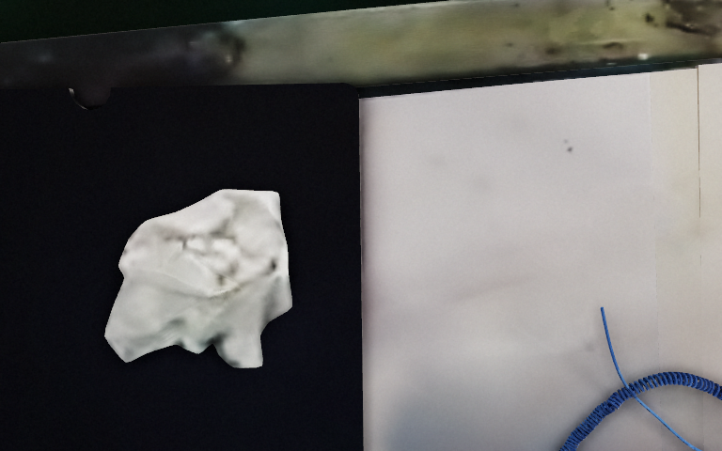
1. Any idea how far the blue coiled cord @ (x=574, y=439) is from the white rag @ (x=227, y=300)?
About 27 cm
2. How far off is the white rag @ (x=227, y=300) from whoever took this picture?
About 38 cm
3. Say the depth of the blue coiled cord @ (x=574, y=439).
About 38 cm
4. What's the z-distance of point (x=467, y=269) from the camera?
About 38 cm
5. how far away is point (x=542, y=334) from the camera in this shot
About 38 cm
